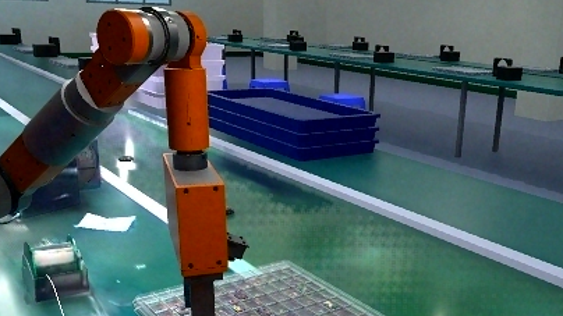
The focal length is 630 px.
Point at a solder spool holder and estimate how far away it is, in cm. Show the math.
Pixel: (46, 261)
Opposite edges: (22, 273), (84, 263)
Size in pixels = sqrt((84 - 22)**2 + (273 - 263)**2) = 63 px
Actual size ~ 10.0 cm
Depth = focal length * actual size / size in pixels = 630 * 10.0 / 63 = 100.0 cm
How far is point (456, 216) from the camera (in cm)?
154.2
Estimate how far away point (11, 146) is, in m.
0.69
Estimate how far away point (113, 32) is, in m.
0.53
